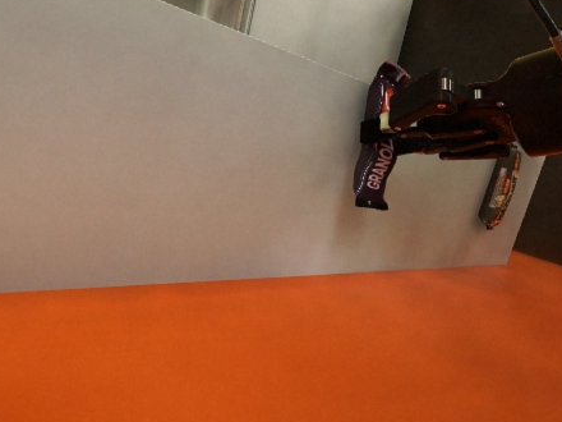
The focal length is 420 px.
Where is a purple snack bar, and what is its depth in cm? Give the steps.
Location: (385, 157)
Edge pixels: (355, 169), (388, 175)
Apparent size = √((388 - 355)² + (175 - 169)²) = 34 px
Physical size ≈ 3.3 cm
Distance from the camera = focal length · physical size / apparent size = 420 · 3.3 / 34 = 40.8 cm
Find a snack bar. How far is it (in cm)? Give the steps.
Location: (496, 192)
Edge pixels: (486, 229), (515, 145)
Apparent size = √((515 - 486)² + (229 - 145)²) = 89 px
Physical size ≈ 12.5 cm
Distance from the camera = focal length · physical size / apparent size = 420 · 12.5 / 89 = 59.0 cm
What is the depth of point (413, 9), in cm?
120.1
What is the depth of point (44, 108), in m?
0.249
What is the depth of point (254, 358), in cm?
25.2
